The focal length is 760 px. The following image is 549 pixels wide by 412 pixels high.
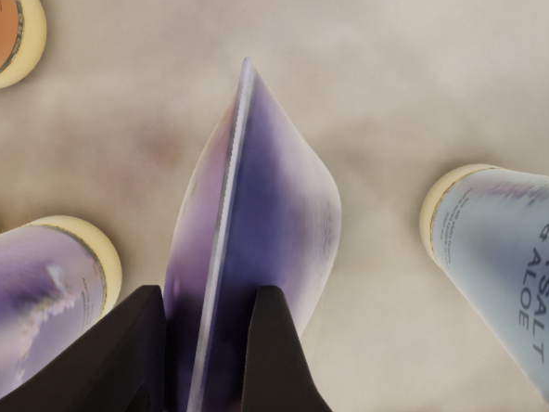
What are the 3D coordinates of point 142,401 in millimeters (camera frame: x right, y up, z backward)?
(-19, -28, -108)

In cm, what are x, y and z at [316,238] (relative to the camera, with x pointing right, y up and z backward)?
(0.8, -0.7, -14.9)

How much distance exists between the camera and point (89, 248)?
0.922 feet

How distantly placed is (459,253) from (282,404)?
0.554 feet

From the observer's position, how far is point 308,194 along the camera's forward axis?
0.14 m

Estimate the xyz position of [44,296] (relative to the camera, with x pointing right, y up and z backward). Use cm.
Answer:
(-6.7, -2.6, -22.4)

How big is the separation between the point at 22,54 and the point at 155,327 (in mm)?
197

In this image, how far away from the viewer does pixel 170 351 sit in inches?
4.58

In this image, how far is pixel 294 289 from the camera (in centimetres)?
12.8

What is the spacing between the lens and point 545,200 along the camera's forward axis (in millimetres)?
191

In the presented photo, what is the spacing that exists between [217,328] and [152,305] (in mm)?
11

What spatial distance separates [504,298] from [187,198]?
0.351 ft

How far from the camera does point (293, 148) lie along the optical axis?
0.13m

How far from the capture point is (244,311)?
4.37 inches

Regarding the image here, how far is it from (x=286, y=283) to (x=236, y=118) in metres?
0.04

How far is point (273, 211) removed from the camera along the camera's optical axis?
114 millimetres

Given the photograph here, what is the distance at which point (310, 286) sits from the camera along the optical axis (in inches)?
5.78
